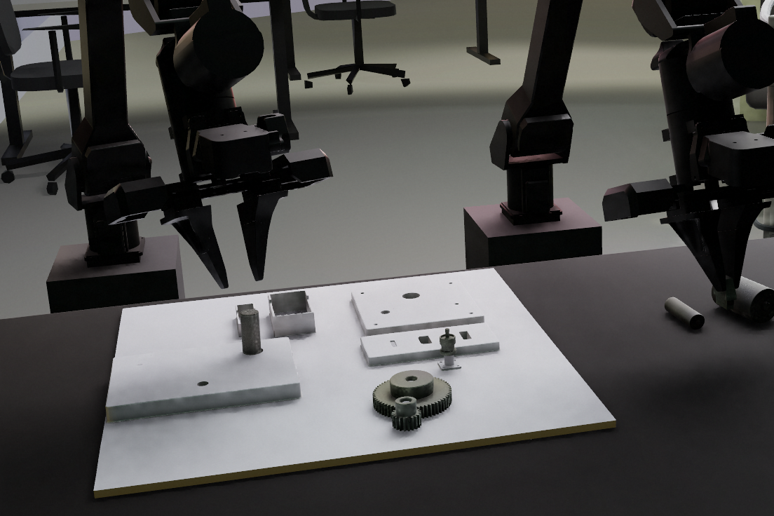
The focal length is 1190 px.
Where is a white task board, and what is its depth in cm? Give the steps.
Position in the image: (308, 405)
Endpoints: (105, 403), (554, 344)
Size in pixels = sqrt((554 - 105)^2 + (403 - 344)^2) = 453 px
Physical size: about 38.2 cm
Depth = focal length * physical size / size in pixels = 1190 * 38.2 / 453 = 100.3 cm
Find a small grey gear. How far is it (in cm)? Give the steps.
Position in the image: (404, 419)
Endpoints: (404, 396), (407, 430)
Size in pixels = sqrt((407 - 404)^2 + (430 - 396)^2) = 34 px
Physical size: about 2.6 cm
Depth = focal length * physical size / size in pixels = 1190 * 2.6 / 34 = 91.0 cm
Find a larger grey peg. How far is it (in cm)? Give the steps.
Position in the image: (253, 331)
Endpoints: (249, 309), (252, 354)
Size in pixels = sqrt((252 - 249)^2 + (354 - 309)^2) = 45 px
Physical size: about 3.9 cm
Depth = focal length * physical size / size in pixels = 1190 * 3.9 / 45 = 103.1 cm
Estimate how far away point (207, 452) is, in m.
0.882
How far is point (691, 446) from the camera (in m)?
0.870
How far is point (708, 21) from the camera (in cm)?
99.1
